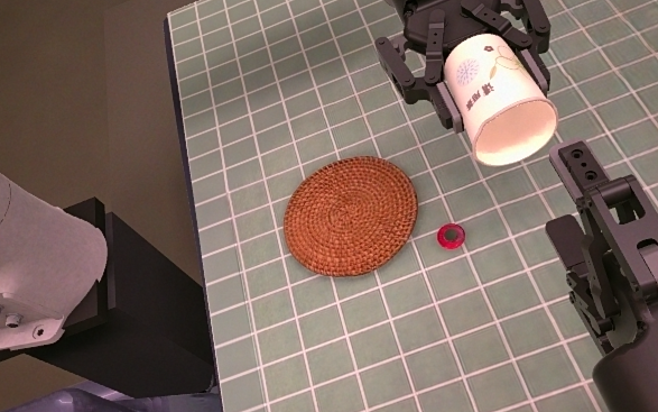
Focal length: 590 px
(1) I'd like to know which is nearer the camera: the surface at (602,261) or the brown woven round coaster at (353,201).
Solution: The surface at (602,261)
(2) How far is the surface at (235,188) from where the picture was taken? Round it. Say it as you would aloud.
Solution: Seventy-three centimetres
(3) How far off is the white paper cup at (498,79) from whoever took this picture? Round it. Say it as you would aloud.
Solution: Forty-one centimetres
